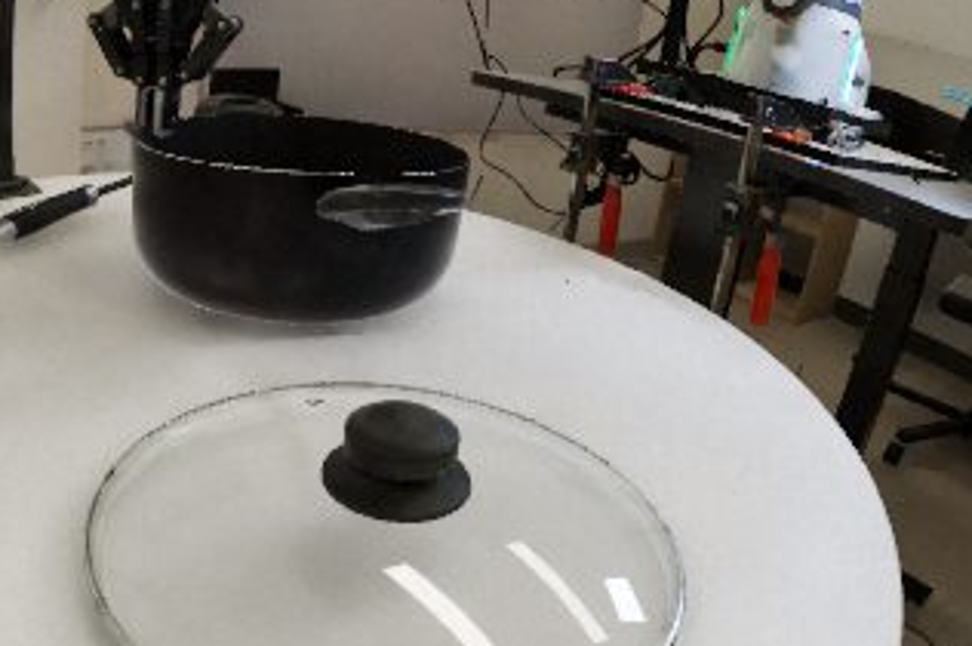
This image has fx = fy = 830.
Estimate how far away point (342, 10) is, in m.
2.12
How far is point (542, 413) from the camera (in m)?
0.47
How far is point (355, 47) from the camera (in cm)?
220.7
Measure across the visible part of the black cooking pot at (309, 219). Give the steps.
Real size ~ 22.0 cm
Edges: (132, 183), (454, 251)
Size in pixels = sqrt((454 - 132)**2 + (251 - 183)**2) = 329 px
